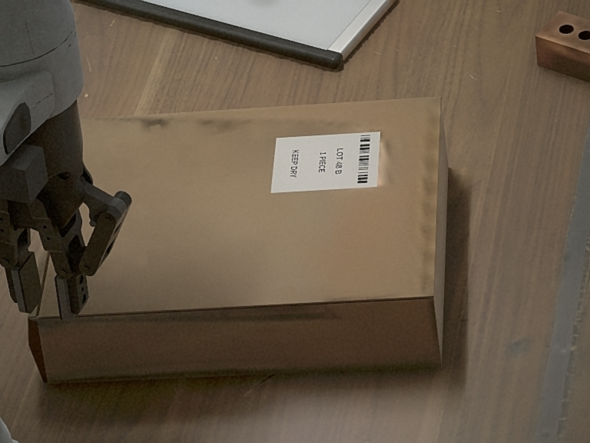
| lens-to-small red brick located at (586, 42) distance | 2.2m. |
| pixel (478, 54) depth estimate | 2.2m. |
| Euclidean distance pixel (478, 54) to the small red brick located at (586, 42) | 0.1m. |
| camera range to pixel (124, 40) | 2.3m. |
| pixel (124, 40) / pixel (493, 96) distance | 0.3m. |
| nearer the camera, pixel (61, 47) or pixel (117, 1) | Pixel (61, 47). |
